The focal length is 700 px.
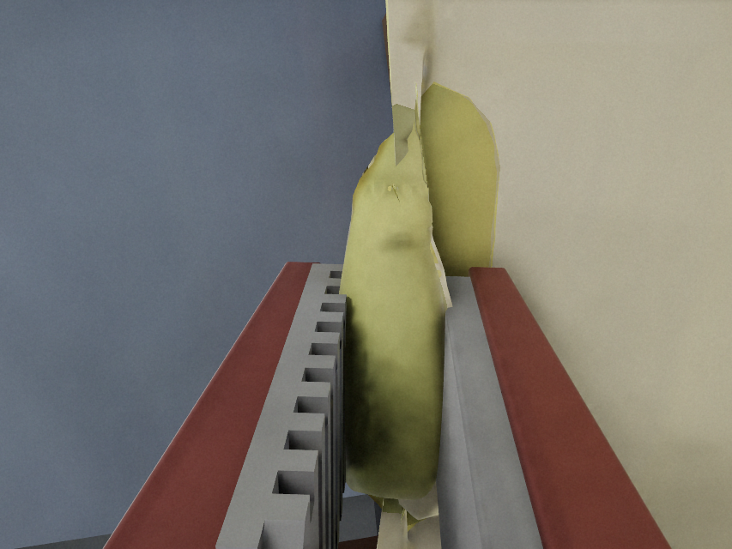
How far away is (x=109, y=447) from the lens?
4.025ft

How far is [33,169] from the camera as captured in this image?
125.5 cm

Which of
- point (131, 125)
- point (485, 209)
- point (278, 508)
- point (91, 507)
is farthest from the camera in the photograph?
point (131, 125)

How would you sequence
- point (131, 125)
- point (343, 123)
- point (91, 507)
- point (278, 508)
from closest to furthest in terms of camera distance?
1. point (278, 508)
2. point (91, 507)
3. point (131, 125)
4. point (343, 123)

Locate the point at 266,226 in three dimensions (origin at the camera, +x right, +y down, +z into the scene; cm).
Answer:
(-18.7, -9.1, 133.1)

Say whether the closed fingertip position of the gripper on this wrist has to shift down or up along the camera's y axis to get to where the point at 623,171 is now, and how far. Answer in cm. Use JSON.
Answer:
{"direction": "up", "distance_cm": 2.0}

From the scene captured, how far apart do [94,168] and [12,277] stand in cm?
23.5

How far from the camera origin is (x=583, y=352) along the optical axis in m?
0.09

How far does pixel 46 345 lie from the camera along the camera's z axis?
48.22 inches

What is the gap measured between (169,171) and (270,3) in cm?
39.2

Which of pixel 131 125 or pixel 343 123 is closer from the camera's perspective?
pixel 131 125

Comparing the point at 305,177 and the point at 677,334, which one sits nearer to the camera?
the point at 677,334

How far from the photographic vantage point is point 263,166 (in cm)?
134.3

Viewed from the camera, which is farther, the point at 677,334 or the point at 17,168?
the point at 17,168

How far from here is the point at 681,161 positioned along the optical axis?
0.08 m

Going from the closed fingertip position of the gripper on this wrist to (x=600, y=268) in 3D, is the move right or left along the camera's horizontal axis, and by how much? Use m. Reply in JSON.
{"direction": "right", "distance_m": 0.025}

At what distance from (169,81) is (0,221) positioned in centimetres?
38.8

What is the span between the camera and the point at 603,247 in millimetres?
82

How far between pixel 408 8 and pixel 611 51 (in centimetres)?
2.3

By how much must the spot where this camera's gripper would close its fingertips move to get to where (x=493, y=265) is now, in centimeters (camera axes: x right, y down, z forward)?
(1.1, -0.9, 0.3)

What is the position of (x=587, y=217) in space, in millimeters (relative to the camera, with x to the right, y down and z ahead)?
(25, -6, 79)

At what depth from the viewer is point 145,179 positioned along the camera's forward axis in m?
1.29

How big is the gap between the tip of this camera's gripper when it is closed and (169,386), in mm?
1250

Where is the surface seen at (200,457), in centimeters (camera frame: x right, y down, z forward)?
(-0.9, 1.0, 4.1)

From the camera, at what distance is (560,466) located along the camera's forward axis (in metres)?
0.04

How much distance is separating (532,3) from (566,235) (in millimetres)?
26

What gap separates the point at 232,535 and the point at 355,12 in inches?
58.64
